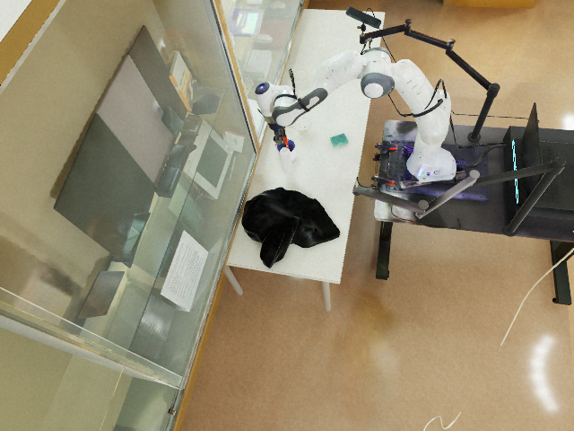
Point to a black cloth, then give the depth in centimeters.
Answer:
[270,224], 196.1 centimeters

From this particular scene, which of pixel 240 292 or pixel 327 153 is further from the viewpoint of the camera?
pixel 240 292

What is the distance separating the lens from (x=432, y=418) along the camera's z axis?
7.582 ft

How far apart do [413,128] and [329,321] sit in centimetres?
122.6

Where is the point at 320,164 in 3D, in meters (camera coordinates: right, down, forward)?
(0.175, -0.264, 2.256)

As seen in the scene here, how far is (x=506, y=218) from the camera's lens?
1913mm

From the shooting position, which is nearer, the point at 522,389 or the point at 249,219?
the point at 249,219

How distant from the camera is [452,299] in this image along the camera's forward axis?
260.7cm

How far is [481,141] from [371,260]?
1.012 meters

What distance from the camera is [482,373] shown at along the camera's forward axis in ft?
7.845

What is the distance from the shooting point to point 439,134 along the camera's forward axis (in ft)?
5.498

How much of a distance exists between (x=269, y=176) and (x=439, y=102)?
0.926 metres

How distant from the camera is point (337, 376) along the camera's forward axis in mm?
2471

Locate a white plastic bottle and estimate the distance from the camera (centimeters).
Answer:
[288,170], 221.8 centimeters

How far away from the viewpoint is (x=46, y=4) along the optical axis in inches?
30.85

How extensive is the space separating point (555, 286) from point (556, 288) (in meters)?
0.016

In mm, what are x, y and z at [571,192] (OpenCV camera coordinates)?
(1190, -96, 1811)

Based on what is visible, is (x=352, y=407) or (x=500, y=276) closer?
(x=352, y=407)

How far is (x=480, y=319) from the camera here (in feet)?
8.311
